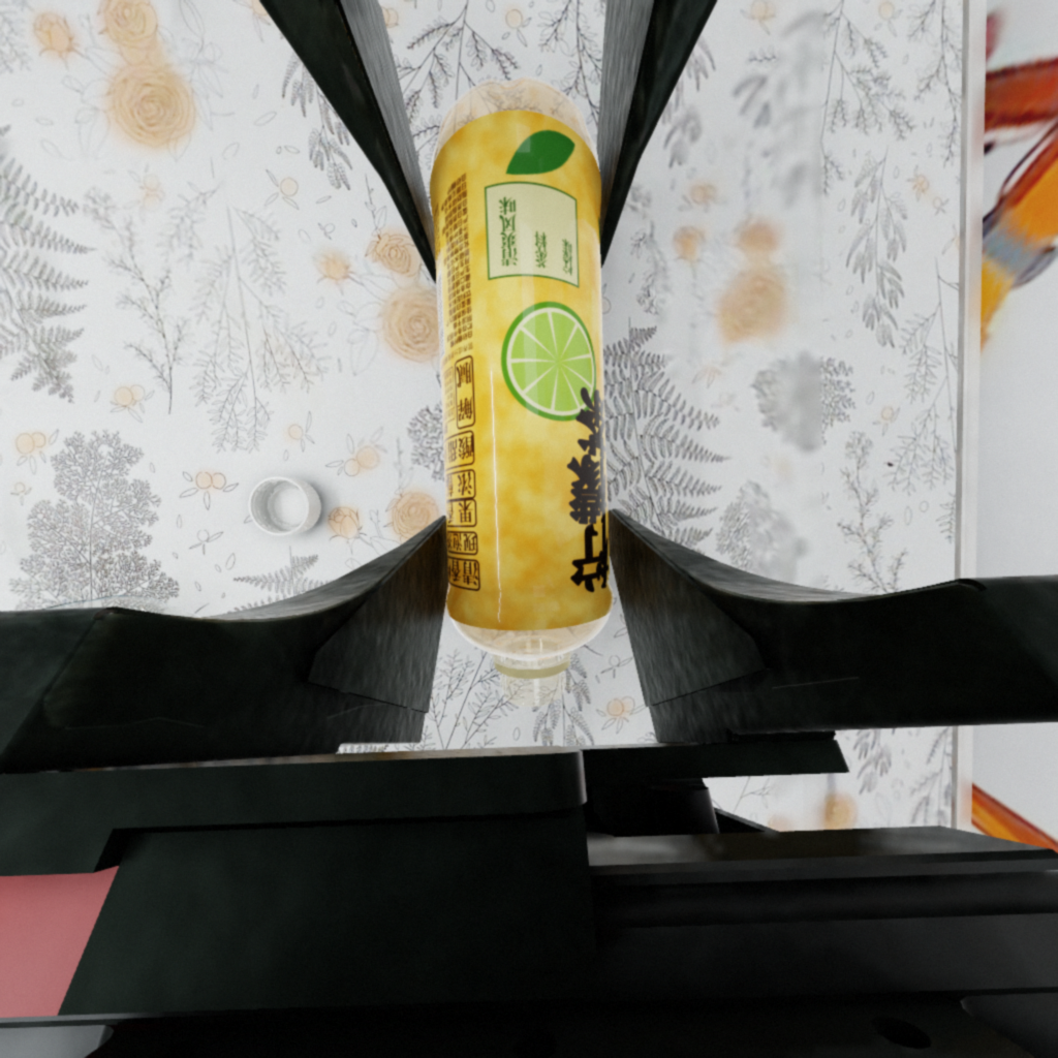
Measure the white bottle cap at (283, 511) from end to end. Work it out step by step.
Actual span ≈ 3.2 cm
Edge pixels: (279, 536), (289, 478)
Apparent span = √((289 − 279)² + (536 − 478)²) = 59 px
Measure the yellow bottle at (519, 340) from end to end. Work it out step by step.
Actual span ≈ 19.6 cm
Edge pixels: (512, 80), (531, 706)
Apparent span = √((531 − 512)² + (706 − 80)²) = 626 px
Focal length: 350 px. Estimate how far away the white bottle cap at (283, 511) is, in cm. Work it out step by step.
Distance = focal length × actual span ÷ apparent span = 350 × 3.2 ÷ 59 = 19.0 cm
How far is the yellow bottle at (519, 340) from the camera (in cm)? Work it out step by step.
Distance = focal length × actual span ÷ apparent span = 350 × 19.6 ÷ 626 = 11.0 cm
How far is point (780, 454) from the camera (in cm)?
21.3
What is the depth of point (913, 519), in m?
0.22
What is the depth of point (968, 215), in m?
0.22
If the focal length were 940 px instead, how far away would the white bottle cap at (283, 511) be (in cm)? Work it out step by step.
Distance = focal length × actual span ÷ apparent span = 940 × 3.2 ÷ 59 = 51.0 cm
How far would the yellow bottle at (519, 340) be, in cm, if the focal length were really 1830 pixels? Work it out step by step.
Distance = focal length × actual span ÷ apparent span = 1830 × 19.6 ÷ 626 = 57.3 cm
